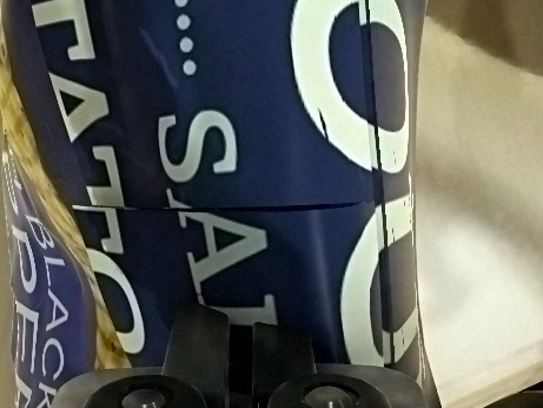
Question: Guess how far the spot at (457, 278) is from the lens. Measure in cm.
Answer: 38.9 cm

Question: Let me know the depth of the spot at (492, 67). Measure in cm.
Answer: 37.9 cm

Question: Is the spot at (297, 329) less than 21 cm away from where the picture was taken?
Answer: yep

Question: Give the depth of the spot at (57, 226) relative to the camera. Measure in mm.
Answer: 205 mm

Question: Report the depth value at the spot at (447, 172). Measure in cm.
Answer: 38.1 cm

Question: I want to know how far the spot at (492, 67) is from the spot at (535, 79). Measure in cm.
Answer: 2.3 cm

